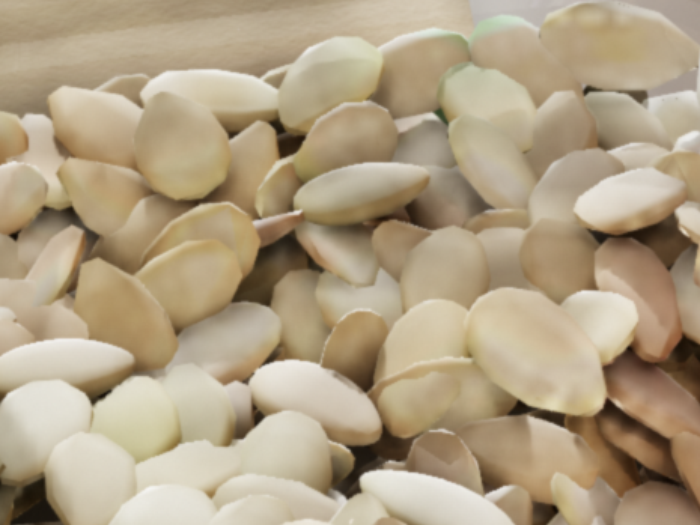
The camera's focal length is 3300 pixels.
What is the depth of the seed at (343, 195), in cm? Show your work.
Actual size ~ 1.8 cm
Edge pixels: (293, 206), (428, 179)
Size in the image = sqrt((428 - 293)**2 + (206 - 179)**2) = 138 px
Depth = focal length * actual size / size in the image = 3300 * 1.8 / 138 = 43.0 cm
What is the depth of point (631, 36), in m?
0.432
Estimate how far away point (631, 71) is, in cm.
43.1
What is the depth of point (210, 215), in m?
0.405
